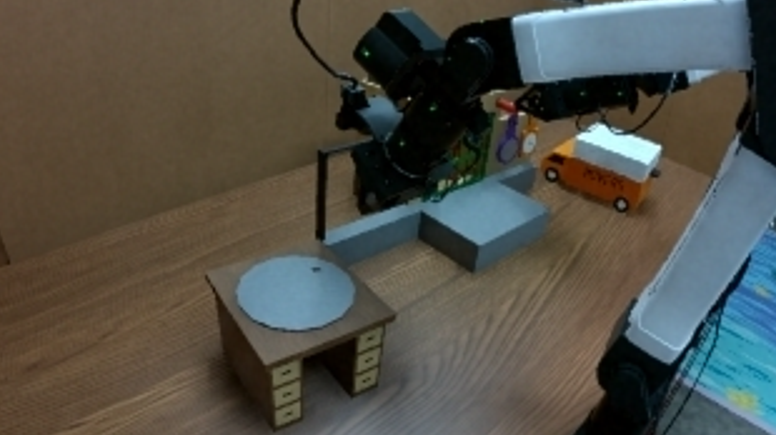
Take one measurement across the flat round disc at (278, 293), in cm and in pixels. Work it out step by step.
Real size: about 12.2 cm
Edge pixels: (235, 293), (355, 293)
Size in pixels = 355 - 235 = 120 px
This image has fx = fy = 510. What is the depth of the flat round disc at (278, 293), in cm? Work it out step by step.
Distance = focal length * real size / size in pixels = 510 * 12.2 / 120 = 51.9 cm
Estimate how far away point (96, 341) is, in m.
0.588
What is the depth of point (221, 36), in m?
0.818
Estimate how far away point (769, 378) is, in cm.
141.7
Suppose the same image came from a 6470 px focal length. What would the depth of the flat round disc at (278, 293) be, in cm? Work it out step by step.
Distance = focal length * real size / size in pixels = 6470 * 12.2 / 120 = 657.8 cm
